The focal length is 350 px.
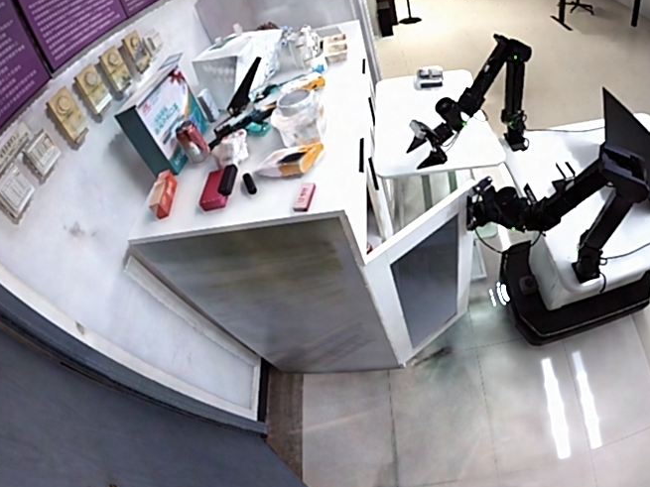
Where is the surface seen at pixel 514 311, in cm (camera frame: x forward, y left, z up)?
(139.2, -83.6, -32.3)

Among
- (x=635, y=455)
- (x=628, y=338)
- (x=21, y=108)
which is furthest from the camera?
(x=628, y=338)

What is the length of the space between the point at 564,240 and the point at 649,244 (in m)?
0.29

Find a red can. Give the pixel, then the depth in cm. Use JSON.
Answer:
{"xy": [194, 151], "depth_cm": 89.8}

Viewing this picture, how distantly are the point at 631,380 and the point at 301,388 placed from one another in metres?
1.57

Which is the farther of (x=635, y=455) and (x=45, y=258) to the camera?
(x=635, y=455)

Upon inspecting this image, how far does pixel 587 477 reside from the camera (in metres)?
0.93

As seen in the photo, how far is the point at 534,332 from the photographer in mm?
1297

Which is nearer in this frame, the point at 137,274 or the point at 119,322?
the point at 119,322

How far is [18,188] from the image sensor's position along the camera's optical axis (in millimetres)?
583

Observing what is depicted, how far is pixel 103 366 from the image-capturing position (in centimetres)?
77.3

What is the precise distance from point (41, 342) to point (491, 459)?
1566 mm

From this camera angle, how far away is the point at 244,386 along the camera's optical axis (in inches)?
57.94

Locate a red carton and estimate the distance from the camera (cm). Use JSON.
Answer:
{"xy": [156, 203], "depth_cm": 80.0}

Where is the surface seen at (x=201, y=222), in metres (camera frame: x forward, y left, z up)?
(0.781, 0.286, 0.044)

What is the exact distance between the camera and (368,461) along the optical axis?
1.32m

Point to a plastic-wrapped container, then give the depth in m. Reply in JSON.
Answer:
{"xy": [300, 112], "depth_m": 0.744}

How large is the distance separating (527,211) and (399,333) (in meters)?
0.68

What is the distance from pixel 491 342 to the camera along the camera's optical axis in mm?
1449

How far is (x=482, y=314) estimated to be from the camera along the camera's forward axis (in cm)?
154.4

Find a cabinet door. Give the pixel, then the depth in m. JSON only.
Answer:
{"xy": [426, 261], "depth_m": 1.017}
